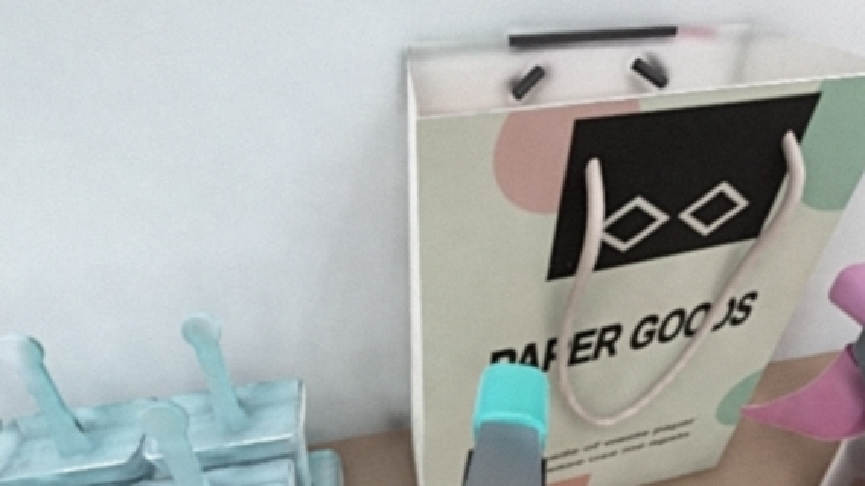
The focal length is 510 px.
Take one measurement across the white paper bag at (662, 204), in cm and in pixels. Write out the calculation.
True size ≈ 23.9 cm
Endpoints: (660, 26), (666, 478)
Apparent size = √((666 − 660)² + (478 − 26)²) = 452 px
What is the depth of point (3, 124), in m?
0.20
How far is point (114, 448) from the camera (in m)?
0.22
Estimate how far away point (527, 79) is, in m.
0.22
